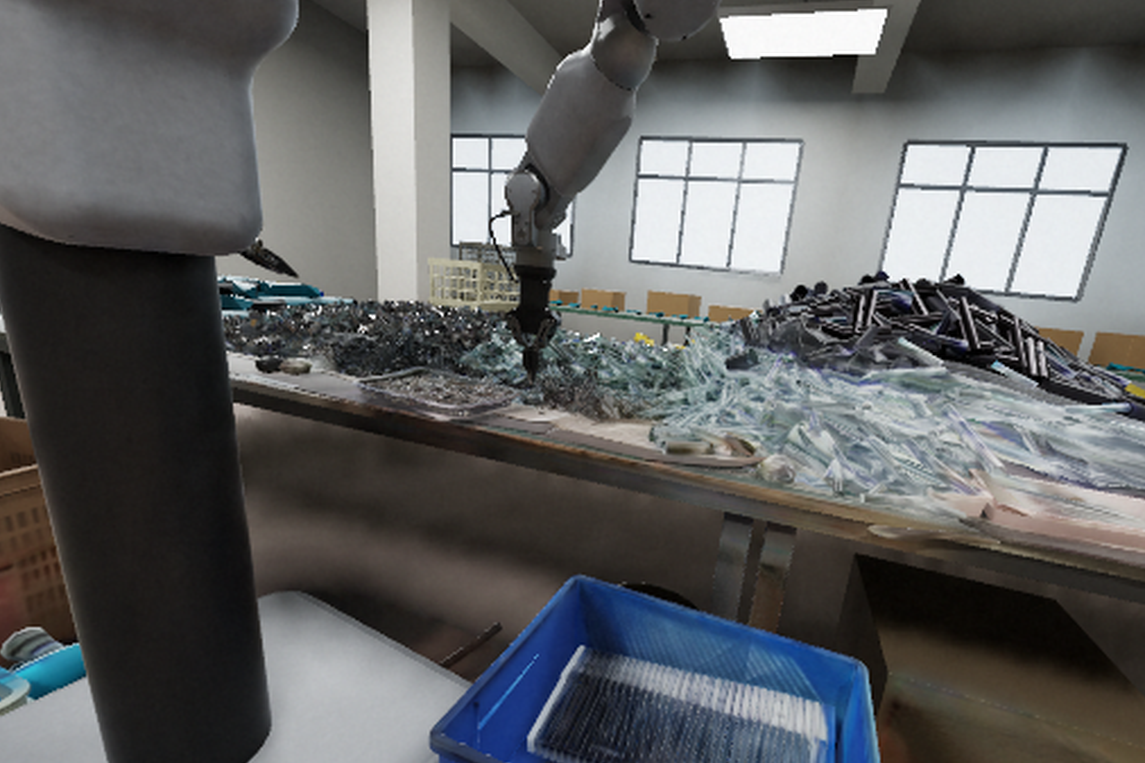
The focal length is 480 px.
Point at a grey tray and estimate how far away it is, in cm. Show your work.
Position in the image: (517, 392)
Opposite edges: (373, 377), (508, 407)
Span in the image = √((508 - 373)² + (407 - 377)²) = 138 px
True span ≈ 26.2 cm
Distance from the camera = focal length · true span / span in the image = 480 · 26.2 / 138 = 91.1 cm
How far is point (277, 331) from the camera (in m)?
1.12
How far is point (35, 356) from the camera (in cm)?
36.5
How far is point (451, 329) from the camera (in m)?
1.17
